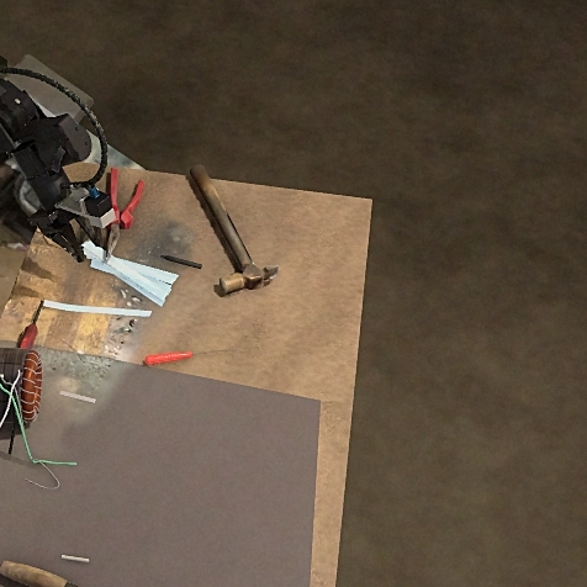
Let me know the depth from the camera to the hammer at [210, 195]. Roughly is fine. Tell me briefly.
Depth: 2.6 metres.

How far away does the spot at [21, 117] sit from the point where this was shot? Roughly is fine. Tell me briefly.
Looks like 2.3 metres.

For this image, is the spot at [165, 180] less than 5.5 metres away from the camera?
Yes

